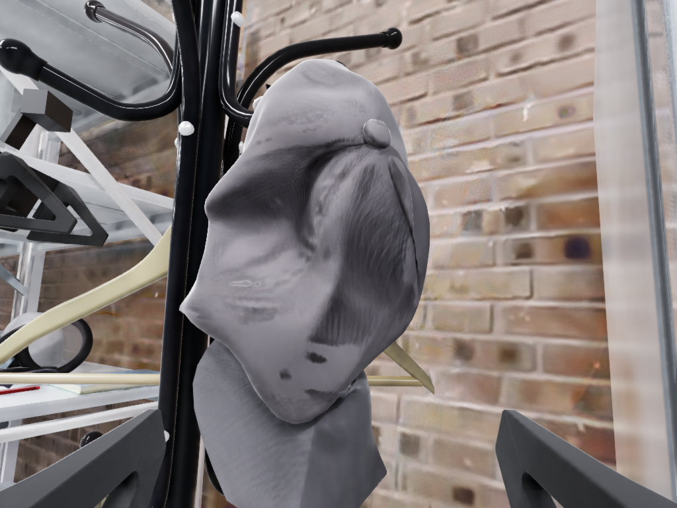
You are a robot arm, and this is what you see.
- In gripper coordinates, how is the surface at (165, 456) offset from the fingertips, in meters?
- Travel 0.13m to the left, 0.17m down and 0.15m forward.
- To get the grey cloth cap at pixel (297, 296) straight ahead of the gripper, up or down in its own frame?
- For pointing at the grey cloth cap at pixel (297, 296), the required vertical shift in the gripper frame is down.
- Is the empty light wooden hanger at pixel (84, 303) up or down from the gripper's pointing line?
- To aim directly at the empty light wooden hanger at pixel (84, 303), the end effector must shift, in its own frame, down.
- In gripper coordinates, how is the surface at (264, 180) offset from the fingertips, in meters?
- Travel 0.04m to the left, 0.04m up and 0.13m forward.
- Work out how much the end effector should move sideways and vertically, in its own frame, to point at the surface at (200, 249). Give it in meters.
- The alignment correction needed for the surface at (200, 249) in the gripper's own frame is 0.11m to the left and 0.03m down.
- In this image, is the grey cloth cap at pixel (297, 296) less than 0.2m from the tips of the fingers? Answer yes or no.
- yes
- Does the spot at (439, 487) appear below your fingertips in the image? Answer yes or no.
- Yes.
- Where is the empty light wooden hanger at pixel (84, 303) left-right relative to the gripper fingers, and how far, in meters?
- Should be 0.23m to the left.
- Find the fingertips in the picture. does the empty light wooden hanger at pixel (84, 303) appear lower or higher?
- The empty light wooden hanger at pixel (84, 303) is higher in the picture.
